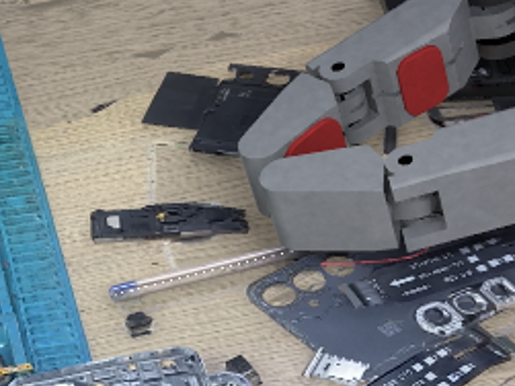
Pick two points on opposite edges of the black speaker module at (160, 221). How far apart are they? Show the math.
Actual span ~ 6.7 cm
Edge pixels: (90, 227), (246, 215)
Span in the image = sqrt((246 - 90)**2 + (227 - 215)**2) = 156 px
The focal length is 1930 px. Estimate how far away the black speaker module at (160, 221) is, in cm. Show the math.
Distance = focal length * actual span / span in the image = 1930 * 6.7 / 156 = 82.9 cm
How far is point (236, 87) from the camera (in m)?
0.907
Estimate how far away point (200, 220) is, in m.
0.835
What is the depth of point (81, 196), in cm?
85.9
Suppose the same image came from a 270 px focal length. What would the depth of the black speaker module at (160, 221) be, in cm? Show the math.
Distance = focal length * actual span / span in the image = 270 * 6.7 / 156 = 11.6 cm
